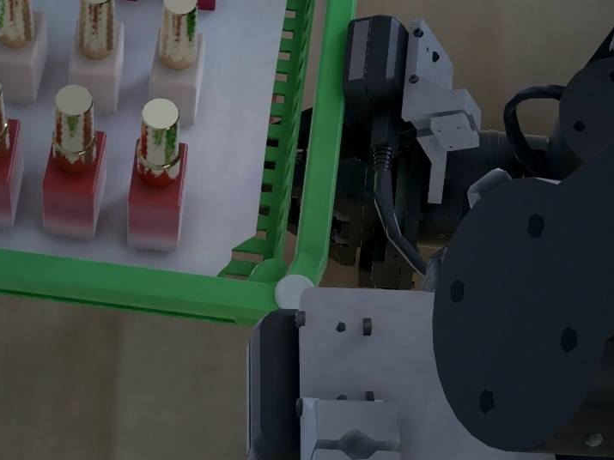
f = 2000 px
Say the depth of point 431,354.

49.8 cm.

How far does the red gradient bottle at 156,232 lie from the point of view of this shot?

83.1 cm.

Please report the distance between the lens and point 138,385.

94.6 cm.

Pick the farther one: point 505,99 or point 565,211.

Point 505,99.

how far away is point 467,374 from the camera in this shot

42.2 cm.

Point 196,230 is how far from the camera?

85.2 cm.

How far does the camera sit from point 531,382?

40.4 cm.

